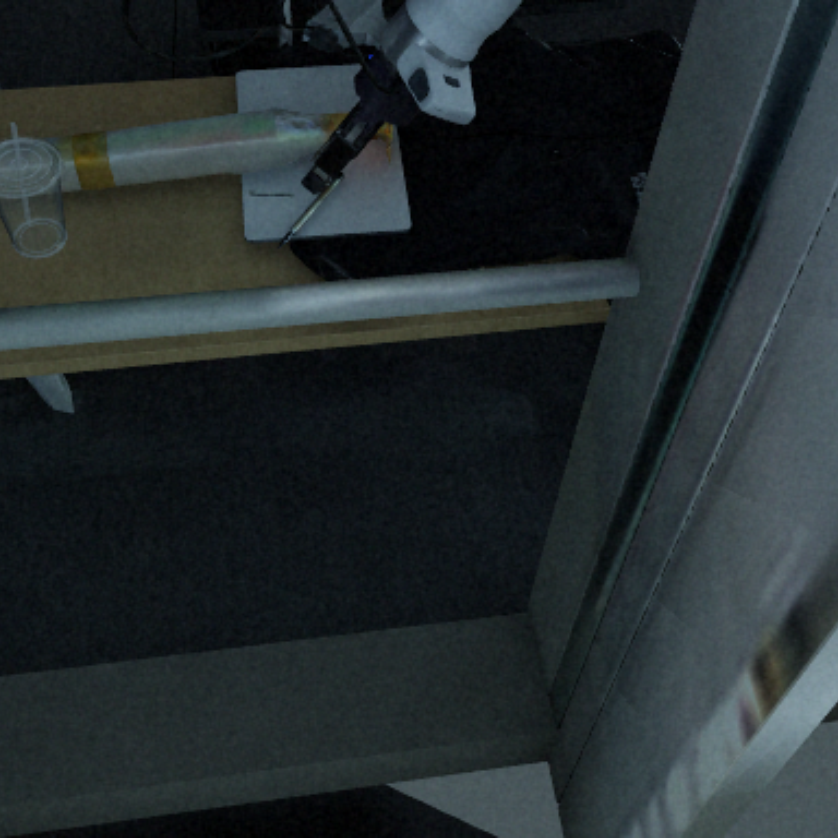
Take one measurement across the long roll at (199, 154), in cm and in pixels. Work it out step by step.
True size ≈ 6.7 cm
Edges: (195, 120), (203, 176)
Size in the image = sqrt((203 - 195)^2 + (176 - 120)^2) = 57 px
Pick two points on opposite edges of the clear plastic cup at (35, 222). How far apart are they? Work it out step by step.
True size ≈ 6.9 cm
Edges: (4, 228), (65, 217)
Size in the image = sqrt((65 - 4)^2 + (228 - 217)^2) = 62 px
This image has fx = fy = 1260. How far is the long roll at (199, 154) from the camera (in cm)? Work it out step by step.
Distance from the camera = focal length * true size / size in the image = 1260 * 6.7 / 57 = 148.1 cm
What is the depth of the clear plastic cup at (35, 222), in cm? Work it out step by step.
Distance from the camera = focal length * true size / size in the image = 1260 * 6.9 / 62 = 140.2 cm
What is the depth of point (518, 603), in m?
2.051
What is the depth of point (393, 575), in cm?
206.6
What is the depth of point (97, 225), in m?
1.527
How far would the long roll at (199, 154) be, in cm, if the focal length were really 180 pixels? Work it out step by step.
Distance from the camera = focal length * true size / size in the image = 180 * 6.7 / 57 = 21.2 cm
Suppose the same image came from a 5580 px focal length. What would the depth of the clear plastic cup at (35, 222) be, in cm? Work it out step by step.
Distance from the camera = focal length * true size / size in the image = 5580 * 6.9 / 62 = 621.0 cm
